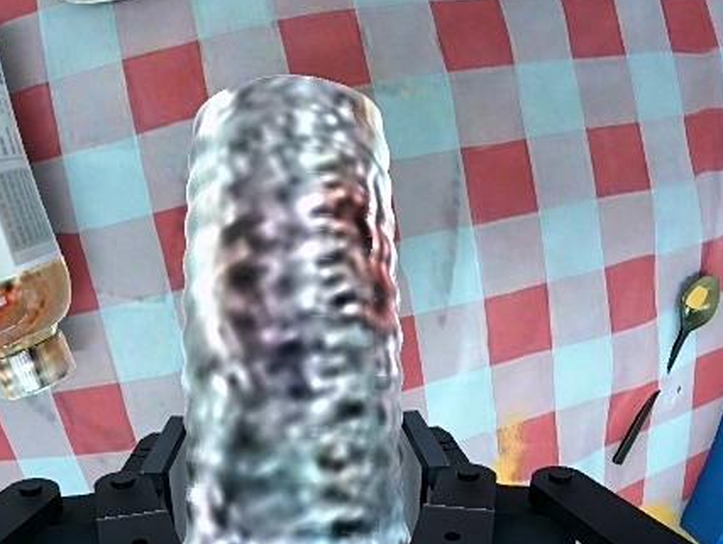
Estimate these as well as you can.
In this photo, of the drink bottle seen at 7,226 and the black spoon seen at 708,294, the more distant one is the black spoon.
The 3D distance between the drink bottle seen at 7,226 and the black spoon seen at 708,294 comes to 39.2cm.
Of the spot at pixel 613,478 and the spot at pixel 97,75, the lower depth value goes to the spot at pixel 97,75.
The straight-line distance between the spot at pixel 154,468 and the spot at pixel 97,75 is 21.0cm.
